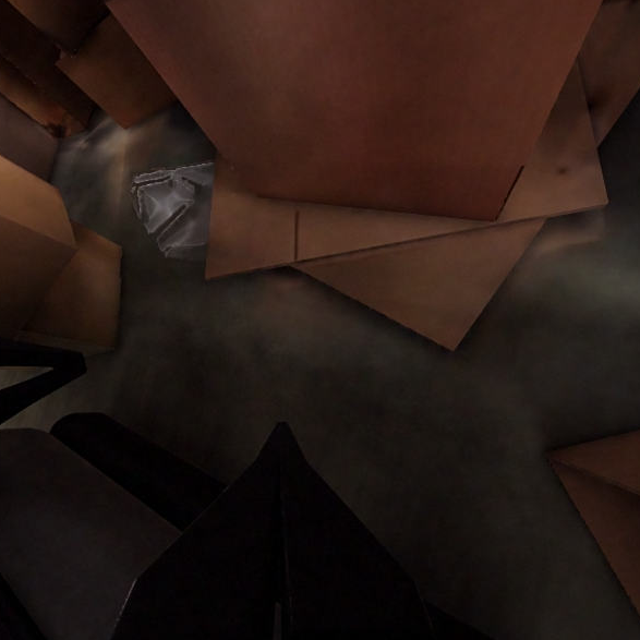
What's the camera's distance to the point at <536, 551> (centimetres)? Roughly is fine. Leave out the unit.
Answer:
22
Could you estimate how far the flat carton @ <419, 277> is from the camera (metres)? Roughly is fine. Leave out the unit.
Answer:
0.27
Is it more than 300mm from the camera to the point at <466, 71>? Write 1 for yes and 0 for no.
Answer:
0
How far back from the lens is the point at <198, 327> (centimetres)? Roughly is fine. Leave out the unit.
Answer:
37
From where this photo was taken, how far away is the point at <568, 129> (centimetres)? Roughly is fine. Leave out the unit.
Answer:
27
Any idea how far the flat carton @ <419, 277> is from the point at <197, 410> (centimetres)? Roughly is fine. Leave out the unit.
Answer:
30
